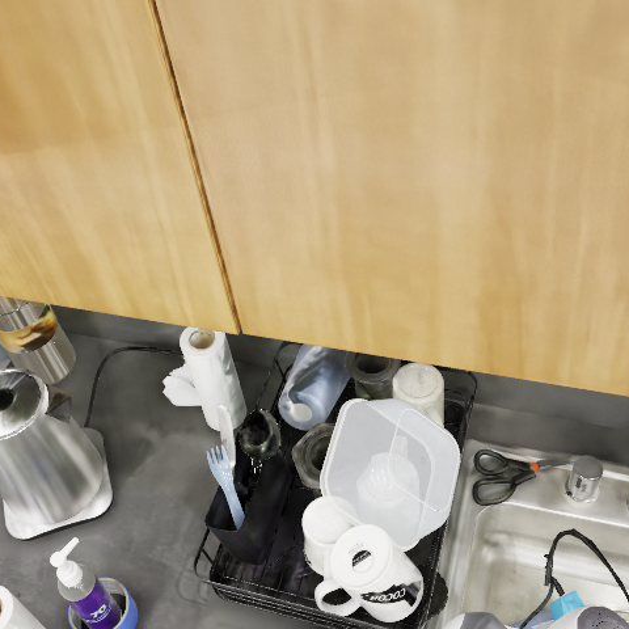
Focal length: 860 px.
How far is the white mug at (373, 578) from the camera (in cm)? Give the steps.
True size ≈ 13.1 cm
Edge pixels: (330, 560), (421, 598)
Size in the image = sqrt((421 - 330)^2 + (598 - 560)^2) = 99 px
Distance = focal length * true size / size in the image = 860 * 13.1 / 99 = 113.8 cm
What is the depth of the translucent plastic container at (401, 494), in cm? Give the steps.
True size ≈ 17.5 cm
Edge pixels: (331, 437), (451, 501)
Size in the image = sqrt((451 - 331)^2 + (501 - 437)^2) = 136 px
Distance = focal length * true size / size in the image = 860 * 17.5 / 136 = 110.7 cm
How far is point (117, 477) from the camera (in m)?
1.353
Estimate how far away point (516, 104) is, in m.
0.561
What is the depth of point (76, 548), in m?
1.284
